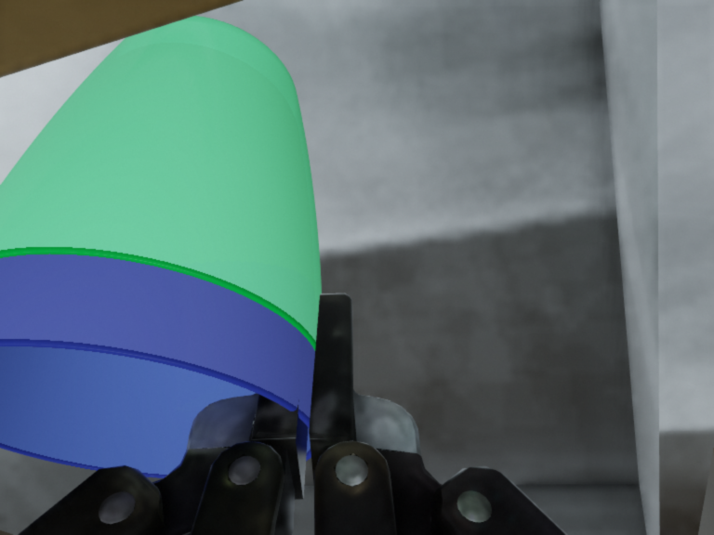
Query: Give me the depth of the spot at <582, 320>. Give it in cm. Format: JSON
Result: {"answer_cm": 29.2}
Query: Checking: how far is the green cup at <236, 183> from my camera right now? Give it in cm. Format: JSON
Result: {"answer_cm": 11.9}
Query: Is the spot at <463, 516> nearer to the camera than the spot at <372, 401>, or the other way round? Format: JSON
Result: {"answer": "spot at <463, 516>"}
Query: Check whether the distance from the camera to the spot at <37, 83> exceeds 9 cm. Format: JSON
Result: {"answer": true}
